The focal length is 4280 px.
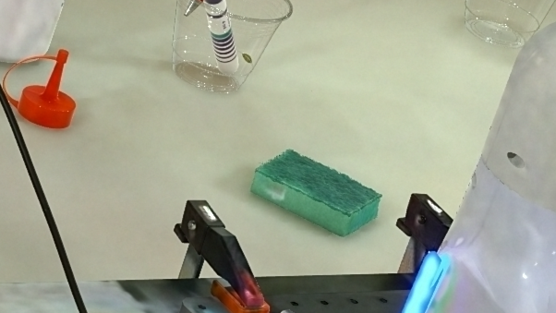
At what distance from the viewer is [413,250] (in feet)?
9.58

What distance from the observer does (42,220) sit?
2991 millimetres

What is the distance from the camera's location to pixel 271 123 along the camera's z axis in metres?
3.27

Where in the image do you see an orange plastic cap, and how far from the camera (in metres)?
(41,98), 3.143 metres

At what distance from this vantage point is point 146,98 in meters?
3.24

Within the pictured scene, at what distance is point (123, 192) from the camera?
10.085 feet

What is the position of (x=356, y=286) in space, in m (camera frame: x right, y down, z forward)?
(0.052, 0.087, 2.864)

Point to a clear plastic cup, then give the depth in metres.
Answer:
(223,63), 3.271 metres

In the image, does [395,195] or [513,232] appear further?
[395,195]

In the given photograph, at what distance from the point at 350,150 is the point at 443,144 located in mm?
101

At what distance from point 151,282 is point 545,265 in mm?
295

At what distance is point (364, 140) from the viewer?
329.7cm

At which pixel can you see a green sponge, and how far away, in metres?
[353, 210], 3.117 metres

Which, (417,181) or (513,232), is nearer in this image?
(513,232)

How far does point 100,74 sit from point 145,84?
0.119 feet

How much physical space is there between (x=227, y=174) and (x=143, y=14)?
0.898 feet

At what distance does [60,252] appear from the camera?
241.9cm

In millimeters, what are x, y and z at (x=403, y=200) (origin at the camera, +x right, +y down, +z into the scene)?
(94, 33, 3214)

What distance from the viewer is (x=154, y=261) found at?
2985mm
